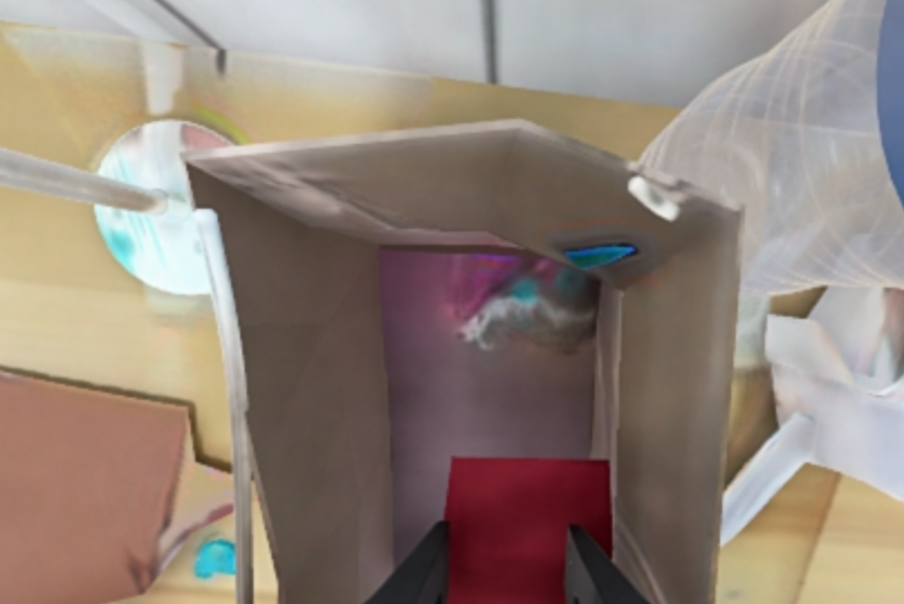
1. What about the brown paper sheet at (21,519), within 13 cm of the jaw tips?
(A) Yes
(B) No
(B)
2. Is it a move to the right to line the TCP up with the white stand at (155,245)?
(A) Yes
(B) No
(B)
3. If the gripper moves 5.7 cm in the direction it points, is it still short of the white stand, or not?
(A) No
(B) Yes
(B)
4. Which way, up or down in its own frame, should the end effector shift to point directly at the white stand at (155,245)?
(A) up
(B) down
(A)
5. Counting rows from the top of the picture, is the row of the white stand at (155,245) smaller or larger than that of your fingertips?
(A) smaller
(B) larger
(A)
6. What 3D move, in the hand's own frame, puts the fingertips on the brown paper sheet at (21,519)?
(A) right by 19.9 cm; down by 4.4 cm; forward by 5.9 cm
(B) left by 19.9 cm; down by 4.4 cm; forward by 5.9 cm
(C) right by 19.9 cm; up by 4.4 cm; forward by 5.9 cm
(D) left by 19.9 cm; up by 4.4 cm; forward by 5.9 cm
(B)
